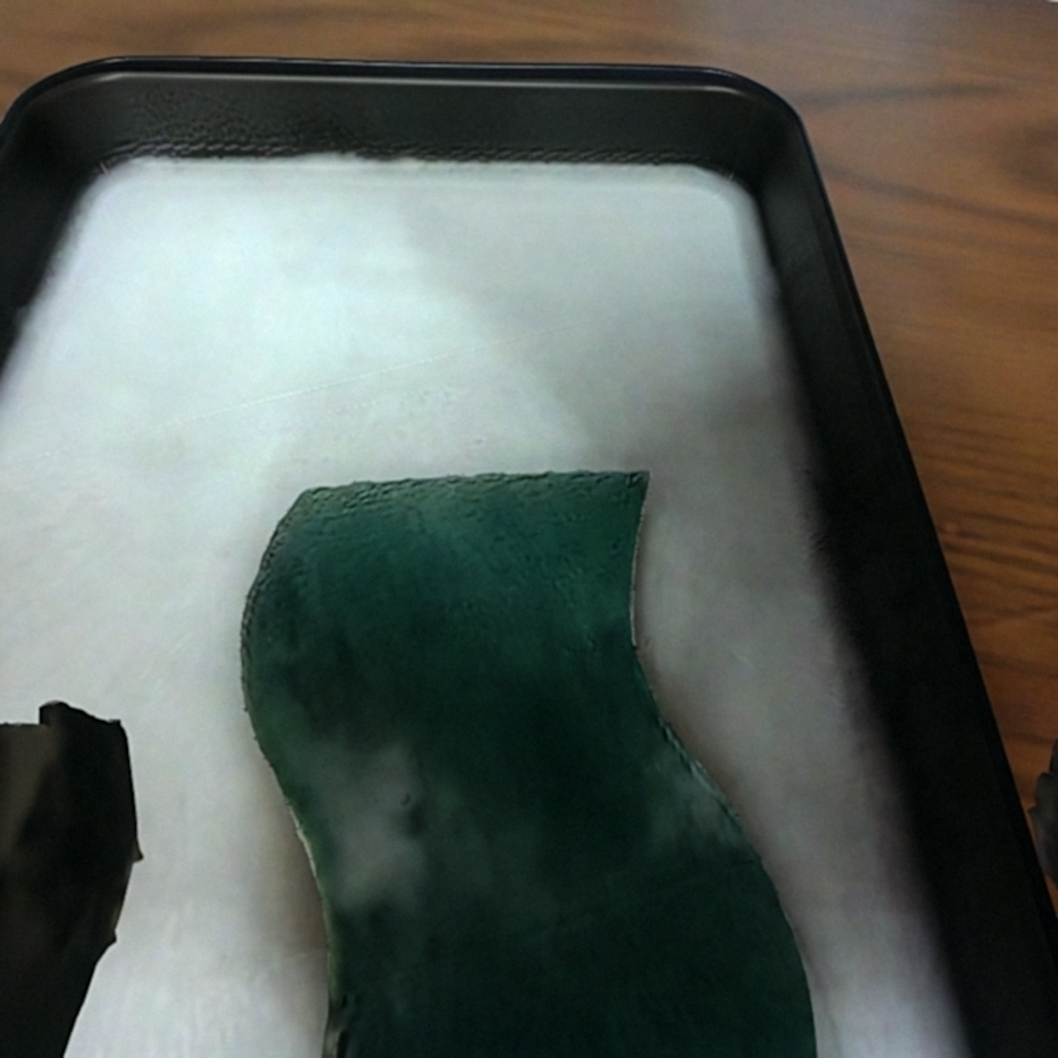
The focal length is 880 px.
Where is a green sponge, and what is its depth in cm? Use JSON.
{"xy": [584, 831], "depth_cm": 12.5}
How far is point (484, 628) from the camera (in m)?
0.141
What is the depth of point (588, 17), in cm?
31.5
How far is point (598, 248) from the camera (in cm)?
21.7
